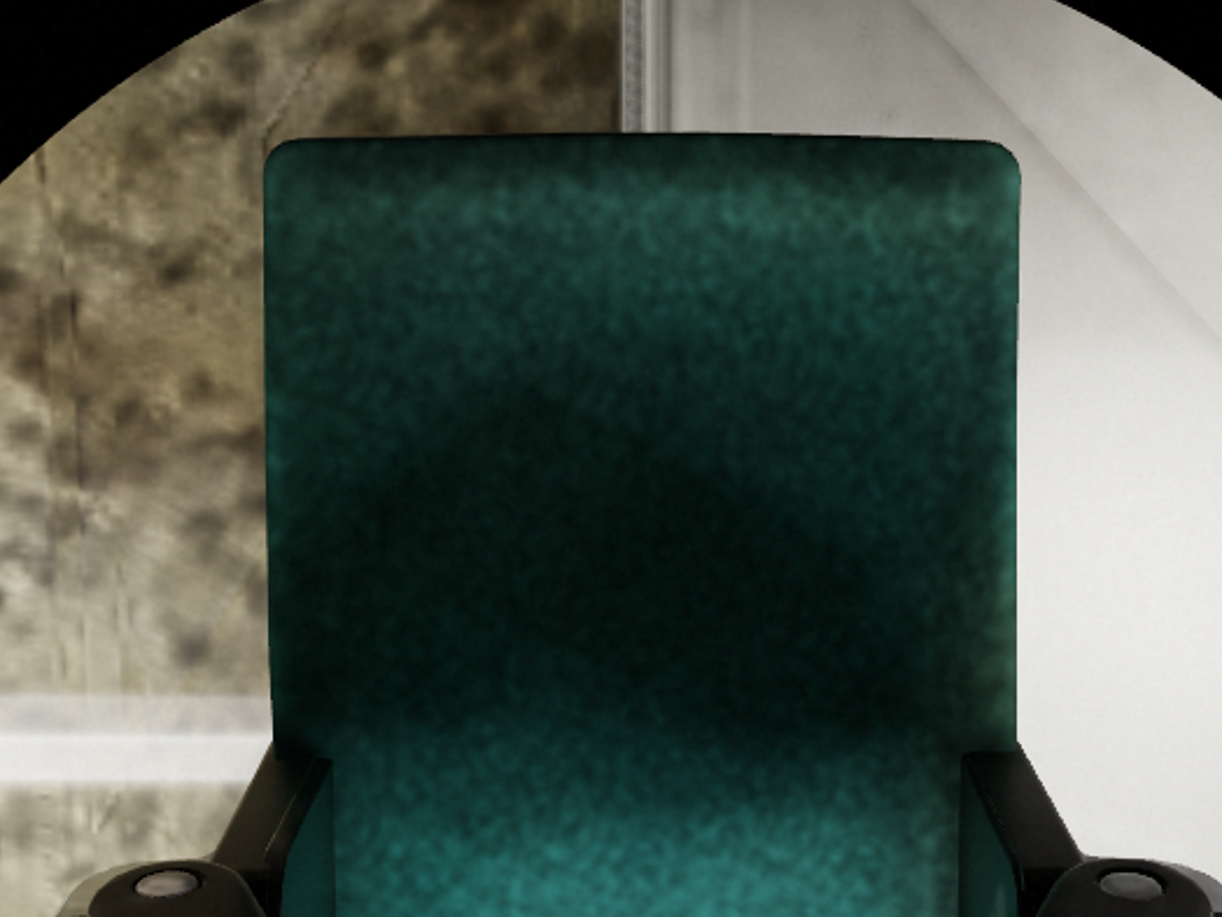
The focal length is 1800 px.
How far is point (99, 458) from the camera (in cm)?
24.0
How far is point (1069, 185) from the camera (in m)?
0.390
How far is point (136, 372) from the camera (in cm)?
23.9
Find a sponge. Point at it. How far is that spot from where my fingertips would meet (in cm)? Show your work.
Where the fingertips would meet: at (647, 804), depth ≈ 18.9 cm
Sponge: at (700, 470), depth ≈ 16.9 cm
Ahead = object depth − fingertip depth = 16.9 − 18.9 = -2.0 cm
Right of the fingertips ≈ 0.5 cm
Down from the fingertips ≈ -3.6 cm
Total distance = √(ahead² + right² + down²) = √((-2.0)² + 0.5² + (-3.6)²) = 4.1 cm
